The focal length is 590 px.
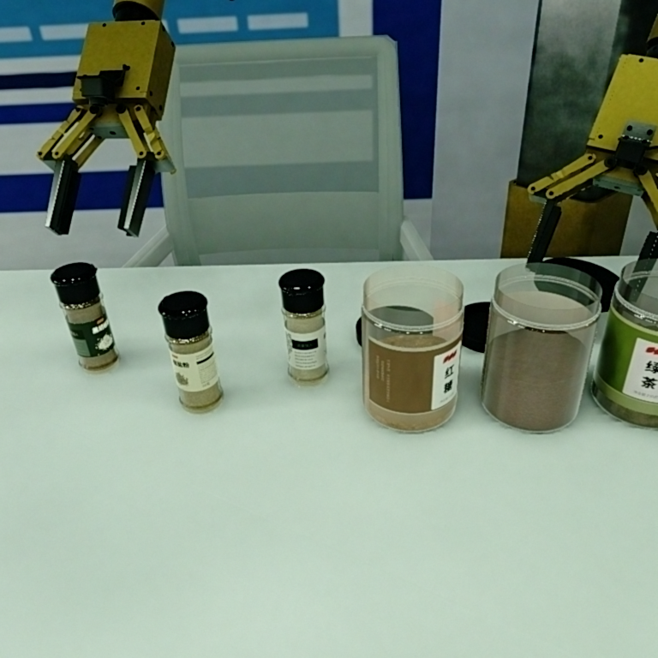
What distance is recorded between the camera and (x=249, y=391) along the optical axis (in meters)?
0.554

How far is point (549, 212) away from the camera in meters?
0.590

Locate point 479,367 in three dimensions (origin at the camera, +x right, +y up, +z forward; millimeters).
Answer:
(146, -38, 569)

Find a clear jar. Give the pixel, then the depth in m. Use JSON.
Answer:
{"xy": [429, 332], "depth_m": 0.441}

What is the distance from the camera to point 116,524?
42.7 cm

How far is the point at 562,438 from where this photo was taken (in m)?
0.482

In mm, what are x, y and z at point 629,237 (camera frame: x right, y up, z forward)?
(1055, 321, 2062)

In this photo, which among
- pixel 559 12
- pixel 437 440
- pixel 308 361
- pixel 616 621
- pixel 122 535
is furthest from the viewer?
pixel 559 12

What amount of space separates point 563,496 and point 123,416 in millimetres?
374

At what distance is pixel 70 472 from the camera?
0.475 metres

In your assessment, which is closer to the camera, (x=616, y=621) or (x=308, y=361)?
(x=616, y=621)

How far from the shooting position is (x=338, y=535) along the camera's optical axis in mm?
411

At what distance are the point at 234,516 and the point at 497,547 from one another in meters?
0.186

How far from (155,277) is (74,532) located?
411mm

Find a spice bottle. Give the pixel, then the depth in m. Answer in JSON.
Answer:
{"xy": [100, 339], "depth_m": 0.570}

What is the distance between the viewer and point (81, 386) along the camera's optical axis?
573 mm

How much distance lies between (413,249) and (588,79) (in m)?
0.361

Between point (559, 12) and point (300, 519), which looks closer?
point (300, 519)

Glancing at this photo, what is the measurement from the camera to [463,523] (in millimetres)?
415
